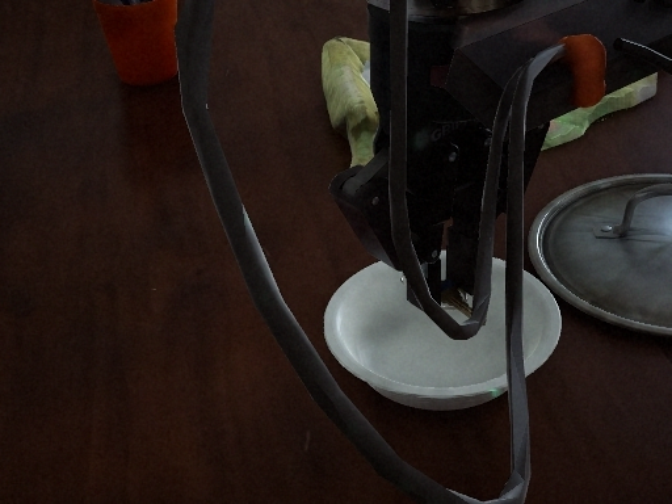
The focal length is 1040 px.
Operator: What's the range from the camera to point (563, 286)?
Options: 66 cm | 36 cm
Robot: 66 cm
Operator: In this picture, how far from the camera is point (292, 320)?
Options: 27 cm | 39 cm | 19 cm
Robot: 19 cm
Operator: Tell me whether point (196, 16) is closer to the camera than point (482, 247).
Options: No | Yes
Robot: Yes
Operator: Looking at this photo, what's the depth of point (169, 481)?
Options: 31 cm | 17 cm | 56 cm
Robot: 56 cm
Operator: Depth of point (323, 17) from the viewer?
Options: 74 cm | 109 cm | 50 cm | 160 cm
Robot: 109 cm
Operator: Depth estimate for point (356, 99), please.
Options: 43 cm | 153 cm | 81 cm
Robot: 81 cm
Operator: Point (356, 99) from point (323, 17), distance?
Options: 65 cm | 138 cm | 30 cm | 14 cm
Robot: 30 cm
